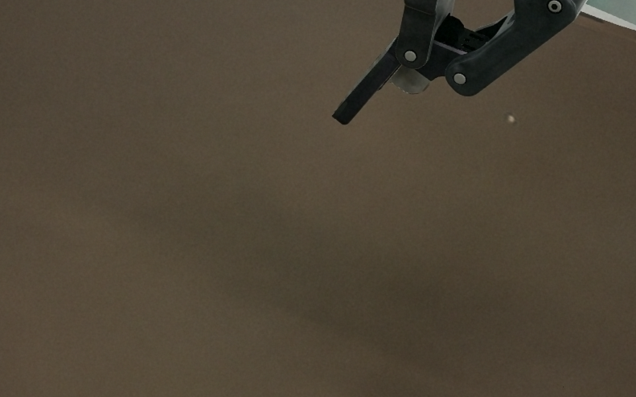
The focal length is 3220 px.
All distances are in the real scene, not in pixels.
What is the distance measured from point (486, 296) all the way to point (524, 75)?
0.169m

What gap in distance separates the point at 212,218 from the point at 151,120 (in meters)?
0.055

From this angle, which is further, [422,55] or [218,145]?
[218,145]

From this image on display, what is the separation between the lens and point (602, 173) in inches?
59.73

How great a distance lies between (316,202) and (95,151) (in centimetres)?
10.8

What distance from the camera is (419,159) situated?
145.8cm

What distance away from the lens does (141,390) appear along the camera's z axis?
1264mm

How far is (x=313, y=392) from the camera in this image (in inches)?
51.73

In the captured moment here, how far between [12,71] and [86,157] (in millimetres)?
51

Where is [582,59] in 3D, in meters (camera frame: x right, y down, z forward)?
(0.130, -0.068, 1.575)

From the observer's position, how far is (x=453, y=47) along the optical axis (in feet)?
3.670

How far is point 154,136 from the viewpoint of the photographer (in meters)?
1.374

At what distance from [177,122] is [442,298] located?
138 mm

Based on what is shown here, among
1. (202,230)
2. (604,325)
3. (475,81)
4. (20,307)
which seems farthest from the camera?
(604,325)

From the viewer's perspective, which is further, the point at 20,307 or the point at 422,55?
the point at 20,307

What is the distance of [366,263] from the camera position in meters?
1.388

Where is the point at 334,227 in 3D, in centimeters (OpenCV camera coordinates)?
(0.7, 1.3, 139.3)

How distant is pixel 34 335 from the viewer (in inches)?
49.40

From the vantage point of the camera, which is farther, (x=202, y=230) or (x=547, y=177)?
(x=547, y=177)

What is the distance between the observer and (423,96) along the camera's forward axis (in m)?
1.493

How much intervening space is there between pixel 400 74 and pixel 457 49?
0.080ft

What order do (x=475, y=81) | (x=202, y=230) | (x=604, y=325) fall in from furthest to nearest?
(x=604, y=325)
(x=202, y=230)
(x=475, y=81)

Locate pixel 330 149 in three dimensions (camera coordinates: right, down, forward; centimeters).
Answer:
(0.5, -2.2, 142.9)
